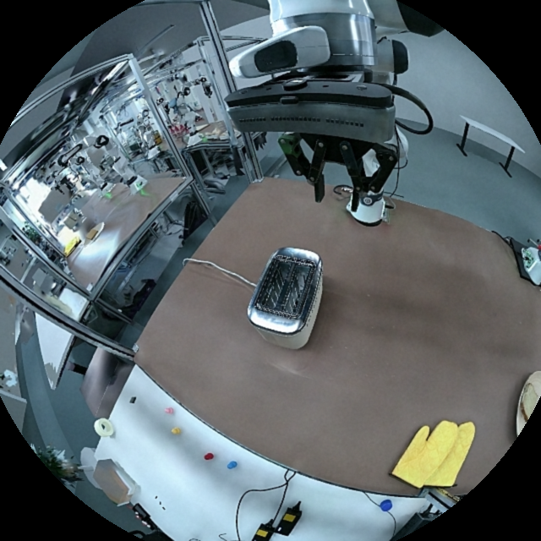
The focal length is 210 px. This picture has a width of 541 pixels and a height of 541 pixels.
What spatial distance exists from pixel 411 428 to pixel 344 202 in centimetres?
96.5

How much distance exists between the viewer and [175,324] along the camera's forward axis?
2.409 feet

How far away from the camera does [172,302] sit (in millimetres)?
797

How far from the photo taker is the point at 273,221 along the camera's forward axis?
0.940 m

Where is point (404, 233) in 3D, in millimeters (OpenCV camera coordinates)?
(579, -159, 748)

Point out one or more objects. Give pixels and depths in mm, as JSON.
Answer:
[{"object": "yellow oven mitt", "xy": [418, 446], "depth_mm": 314}]

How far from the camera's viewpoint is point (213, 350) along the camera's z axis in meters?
0.647

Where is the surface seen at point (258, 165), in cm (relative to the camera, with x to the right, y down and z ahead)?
(-7.2, -61.9, 110.0)

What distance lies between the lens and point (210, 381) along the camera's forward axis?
58.6 centimetres

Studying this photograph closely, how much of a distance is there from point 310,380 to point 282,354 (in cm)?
12.0

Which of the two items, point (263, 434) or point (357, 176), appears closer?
point (357, 176)

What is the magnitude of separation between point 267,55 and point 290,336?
1.597 feet

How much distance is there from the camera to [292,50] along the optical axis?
0.267 ft

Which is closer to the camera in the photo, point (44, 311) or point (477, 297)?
point (44, 311)

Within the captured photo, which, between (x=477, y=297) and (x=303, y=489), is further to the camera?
(x=477, y=297)

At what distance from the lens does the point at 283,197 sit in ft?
3.381

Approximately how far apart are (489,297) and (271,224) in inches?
41.01

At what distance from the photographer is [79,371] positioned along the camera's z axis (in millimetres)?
902
